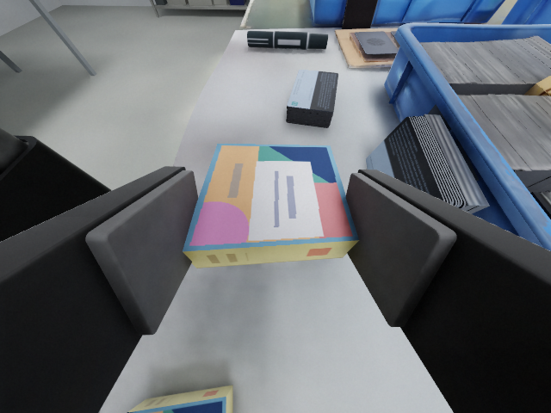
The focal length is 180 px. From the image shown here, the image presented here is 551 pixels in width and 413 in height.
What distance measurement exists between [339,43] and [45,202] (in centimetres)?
50.4

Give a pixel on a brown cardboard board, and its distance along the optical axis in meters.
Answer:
(354, 57), 0.296 meters

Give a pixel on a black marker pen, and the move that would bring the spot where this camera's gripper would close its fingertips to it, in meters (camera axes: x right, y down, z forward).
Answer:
(321, 40), offset (0.080, -0.284, 0.241)

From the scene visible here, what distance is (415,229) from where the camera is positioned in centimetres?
3.5

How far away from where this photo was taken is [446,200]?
0.11 meters

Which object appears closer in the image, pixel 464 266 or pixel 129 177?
pixel 464 266

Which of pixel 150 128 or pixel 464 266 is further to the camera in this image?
pixel 150 128

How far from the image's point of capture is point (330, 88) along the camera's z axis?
22.4 centimetres

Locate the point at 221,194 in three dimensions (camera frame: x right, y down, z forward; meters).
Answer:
(-0.019, -0.004, 0.064)

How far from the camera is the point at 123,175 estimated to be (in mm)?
1181

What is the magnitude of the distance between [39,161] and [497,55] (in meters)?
0.53

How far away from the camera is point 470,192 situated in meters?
0.11

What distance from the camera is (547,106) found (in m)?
0.15

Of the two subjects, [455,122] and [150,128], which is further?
[150,128]

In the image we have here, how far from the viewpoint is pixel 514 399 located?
0.02 meters

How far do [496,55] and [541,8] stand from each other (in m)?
0.24

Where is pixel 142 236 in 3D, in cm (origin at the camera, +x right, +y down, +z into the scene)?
(-2.6, 0.6, 3.5)

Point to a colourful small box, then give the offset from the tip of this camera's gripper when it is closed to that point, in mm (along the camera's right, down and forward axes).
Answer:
(256, 227), offset (-5, 7, -9)

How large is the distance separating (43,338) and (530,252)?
2.53 inches

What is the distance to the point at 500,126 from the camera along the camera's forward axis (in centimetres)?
13.7
